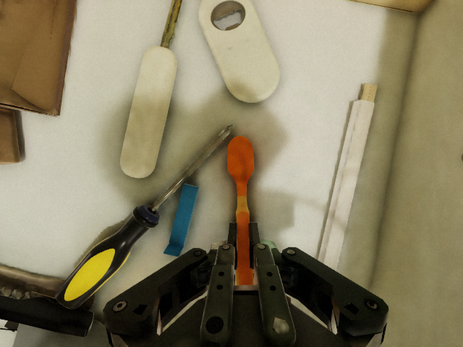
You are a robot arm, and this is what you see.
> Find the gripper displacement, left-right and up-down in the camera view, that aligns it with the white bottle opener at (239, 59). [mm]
Left by 3 mm; up by 150 mm.
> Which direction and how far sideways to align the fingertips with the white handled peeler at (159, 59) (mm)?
Left by 69 mm.
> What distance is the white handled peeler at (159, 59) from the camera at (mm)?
163 mm.
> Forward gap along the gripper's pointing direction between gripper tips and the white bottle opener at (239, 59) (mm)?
26 mm.
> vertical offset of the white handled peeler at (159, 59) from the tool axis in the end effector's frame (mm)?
Up by 147 mm.
